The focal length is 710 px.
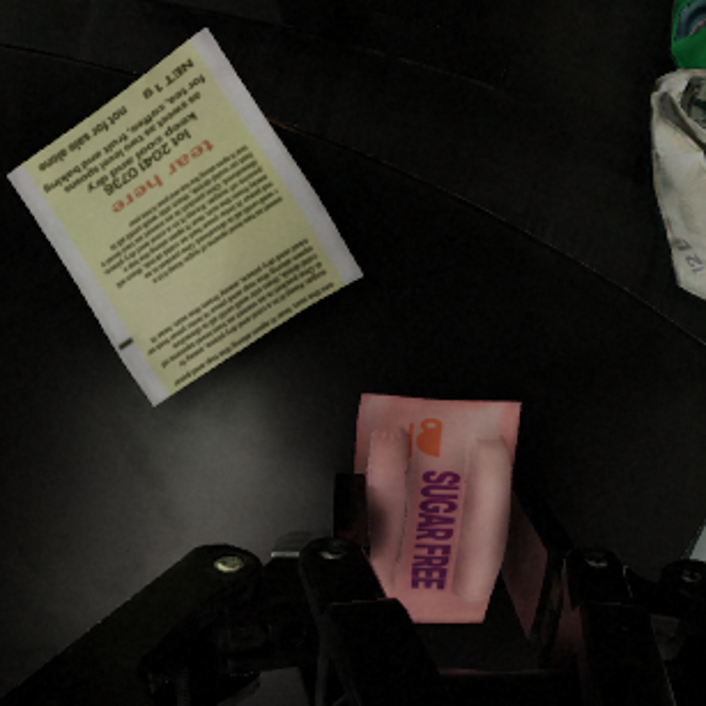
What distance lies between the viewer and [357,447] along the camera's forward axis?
16.3 cm

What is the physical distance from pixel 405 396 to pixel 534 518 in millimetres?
41

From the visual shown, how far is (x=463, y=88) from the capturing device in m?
1.07

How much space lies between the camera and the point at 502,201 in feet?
3.66

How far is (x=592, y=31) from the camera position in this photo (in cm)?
105.0

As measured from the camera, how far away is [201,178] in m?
0.15

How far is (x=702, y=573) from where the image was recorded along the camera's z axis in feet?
0.39

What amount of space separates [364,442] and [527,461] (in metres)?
0.04

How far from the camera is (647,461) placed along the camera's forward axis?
169mm

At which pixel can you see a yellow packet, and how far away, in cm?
(182, 192), 14.8 cm

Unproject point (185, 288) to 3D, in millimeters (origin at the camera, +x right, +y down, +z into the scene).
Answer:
(-37, -15, 153)

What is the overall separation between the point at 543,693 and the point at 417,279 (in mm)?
95

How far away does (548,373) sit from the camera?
163 millimetres

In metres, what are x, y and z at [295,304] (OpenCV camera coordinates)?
(-0.013, -0.011, 0.156)
